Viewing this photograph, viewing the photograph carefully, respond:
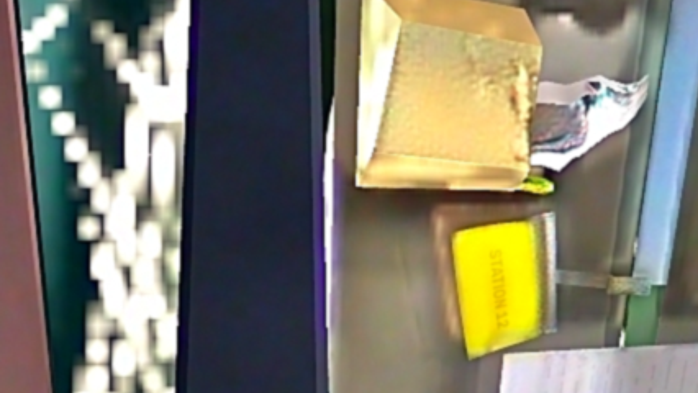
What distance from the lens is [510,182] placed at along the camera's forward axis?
883mm

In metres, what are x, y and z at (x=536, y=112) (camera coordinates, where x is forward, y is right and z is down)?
(0.844, 0.107, -0.048)

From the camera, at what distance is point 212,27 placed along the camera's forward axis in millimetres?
197

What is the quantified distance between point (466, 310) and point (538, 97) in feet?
0.547

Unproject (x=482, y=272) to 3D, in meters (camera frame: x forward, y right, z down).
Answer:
(0.931, 0.084, 0.048)

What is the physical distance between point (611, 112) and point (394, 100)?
13.0 centimetres

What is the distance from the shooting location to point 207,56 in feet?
0.636

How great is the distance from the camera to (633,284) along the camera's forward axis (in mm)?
942

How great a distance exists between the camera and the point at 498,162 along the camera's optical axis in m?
0.832

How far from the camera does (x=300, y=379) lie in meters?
0.168

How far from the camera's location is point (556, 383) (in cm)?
97.2

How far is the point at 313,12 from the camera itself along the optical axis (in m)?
0.200

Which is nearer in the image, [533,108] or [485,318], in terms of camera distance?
[533,108]

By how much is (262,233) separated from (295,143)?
0.047 ft

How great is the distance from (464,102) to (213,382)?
2.178 ft

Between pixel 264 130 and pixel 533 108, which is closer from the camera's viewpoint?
pixel 264 130

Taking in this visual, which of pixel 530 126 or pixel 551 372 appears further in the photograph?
pixel 551 372
